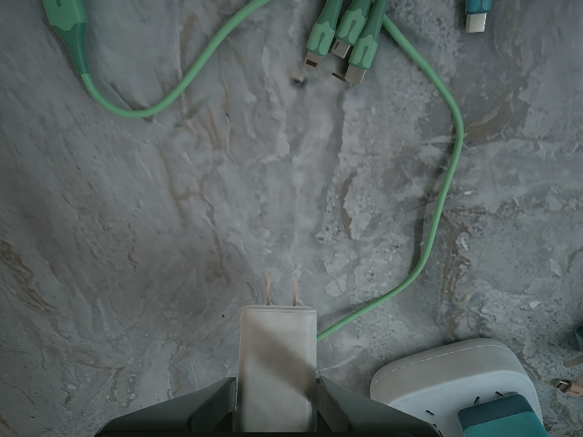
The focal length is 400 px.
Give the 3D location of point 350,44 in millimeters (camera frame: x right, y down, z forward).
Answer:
(25, -74, 171)

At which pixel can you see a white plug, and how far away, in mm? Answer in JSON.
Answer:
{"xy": [269, 380], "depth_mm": 152}

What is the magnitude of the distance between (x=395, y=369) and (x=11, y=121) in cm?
25.5

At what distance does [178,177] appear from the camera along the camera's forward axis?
0.678 feet

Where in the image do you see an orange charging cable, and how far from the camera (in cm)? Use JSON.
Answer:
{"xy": [573, 389], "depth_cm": 27.0}

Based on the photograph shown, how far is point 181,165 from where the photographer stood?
8.02 inches

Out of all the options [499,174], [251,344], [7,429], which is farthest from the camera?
[7,429]

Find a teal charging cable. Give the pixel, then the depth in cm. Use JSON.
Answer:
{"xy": [477, 17], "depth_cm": 16.9}

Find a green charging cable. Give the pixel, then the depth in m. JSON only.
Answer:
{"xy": [349, 33], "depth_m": 0.169}

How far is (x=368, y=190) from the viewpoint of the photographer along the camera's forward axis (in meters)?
0.21

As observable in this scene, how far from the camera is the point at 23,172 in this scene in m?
0.20

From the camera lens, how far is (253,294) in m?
0.24

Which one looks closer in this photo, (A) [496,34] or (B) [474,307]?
(A) [496,34]

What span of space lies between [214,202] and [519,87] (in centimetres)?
15.9

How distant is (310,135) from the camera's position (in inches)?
7.76

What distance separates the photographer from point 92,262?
230 millimetres

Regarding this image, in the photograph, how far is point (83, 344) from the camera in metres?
0.26

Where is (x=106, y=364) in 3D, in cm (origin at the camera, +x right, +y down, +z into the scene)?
(-12.3, 9.7, 26.6)

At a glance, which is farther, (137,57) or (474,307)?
(474,307)

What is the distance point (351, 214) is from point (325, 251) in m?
0.03

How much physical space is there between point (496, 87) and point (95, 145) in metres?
0.20
